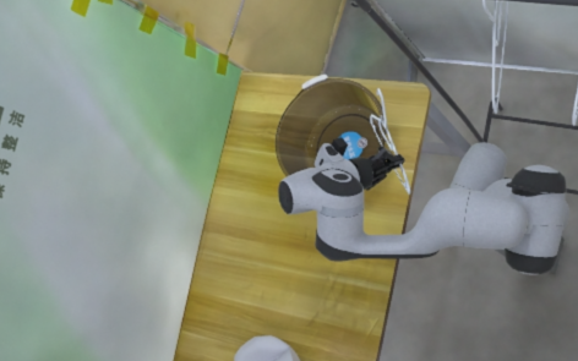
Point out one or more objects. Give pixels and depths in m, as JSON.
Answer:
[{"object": "white clothes hanger", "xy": [495, 11], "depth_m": 1.445}]

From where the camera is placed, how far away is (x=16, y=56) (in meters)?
1.90

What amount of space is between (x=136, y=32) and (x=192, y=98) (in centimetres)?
30.2

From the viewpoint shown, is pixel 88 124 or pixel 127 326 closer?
pixel 88 124

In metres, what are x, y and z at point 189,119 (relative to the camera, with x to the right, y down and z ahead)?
(-0.333, -0.206, 2.380)

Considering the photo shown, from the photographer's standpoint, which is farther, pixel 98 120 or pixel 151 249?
pixel 151 249

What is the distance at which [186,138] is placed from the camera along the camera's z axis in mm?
2380

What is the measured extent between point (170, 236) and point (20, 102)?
2.214ft

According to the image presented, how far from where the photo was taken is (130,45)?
217.3 centimetres

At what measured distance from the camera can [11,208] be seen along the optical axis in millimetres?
1917

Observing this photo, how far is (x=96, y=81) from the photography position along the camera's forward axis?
6.862ft

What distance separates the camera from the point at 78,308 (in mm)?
2097

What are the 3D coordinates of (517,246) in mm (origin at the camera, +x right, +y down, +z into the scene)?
(447, 130, 1328)

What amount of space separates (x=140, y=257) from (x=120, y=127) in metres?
0.42

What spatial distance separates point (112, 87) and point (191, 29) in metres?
0.37

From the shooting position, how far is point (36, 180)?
6.454 feet

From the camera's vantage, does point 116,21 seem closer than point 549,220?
No

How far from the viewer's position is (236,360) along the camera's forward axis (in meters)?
2.22
